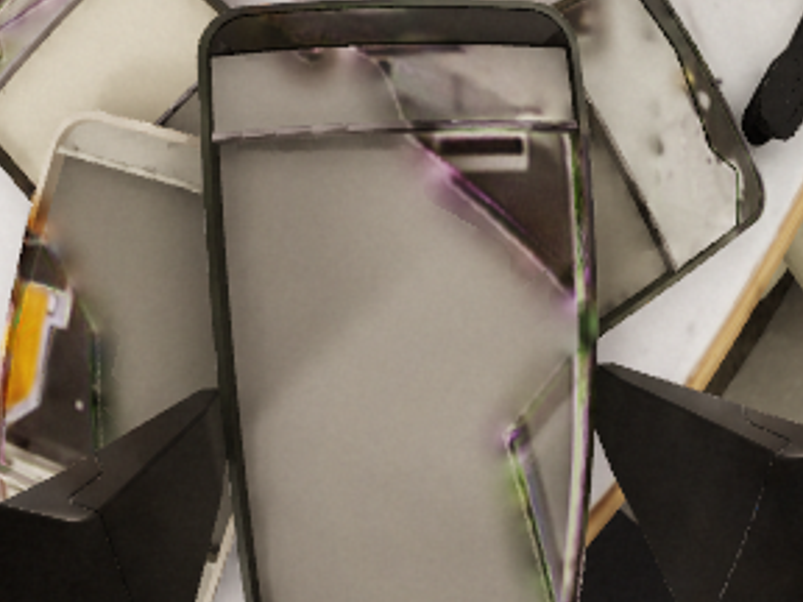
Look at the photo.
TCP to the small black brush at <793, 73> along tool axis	3 centimeters
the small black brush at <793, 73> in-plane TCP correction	Right by 11 centimeters, up by 8 centimeters
